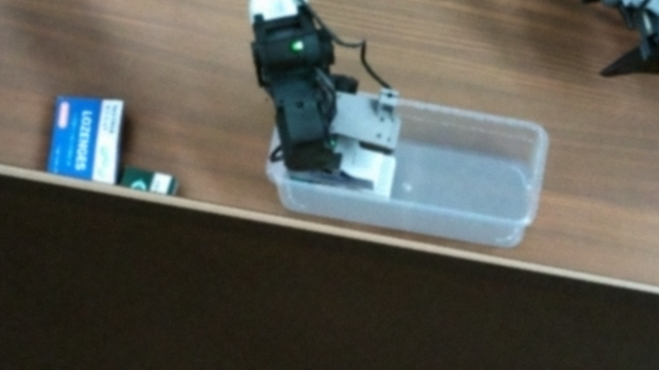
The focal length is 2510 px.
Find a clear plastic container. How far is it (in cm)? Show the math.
Location: (494, 179)
Edge pixels: (394, 228), (417, 101)
Apparent span = sqrt((417 - 394)^2 + (228 - 101)^2) = 129 px
Real span ≈ 15.3 cm
Depth = focal length * real span / apparent span = 2510 * 15.3 / 129 = 297.7 cm
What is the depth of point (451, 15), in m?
3.111
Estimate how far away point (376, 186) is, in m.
2.978
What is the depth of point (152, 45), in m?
3.102
